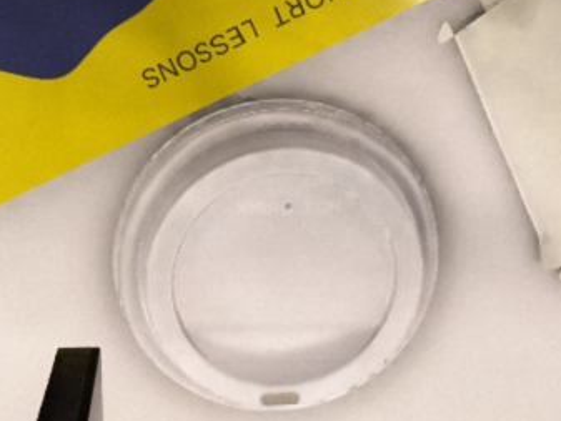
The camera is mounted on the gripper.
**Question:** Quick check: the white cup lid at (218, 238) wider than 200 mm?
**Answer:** nope

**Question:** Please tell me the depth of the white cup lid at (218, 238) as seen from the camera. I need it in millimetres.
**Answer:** 253 mm

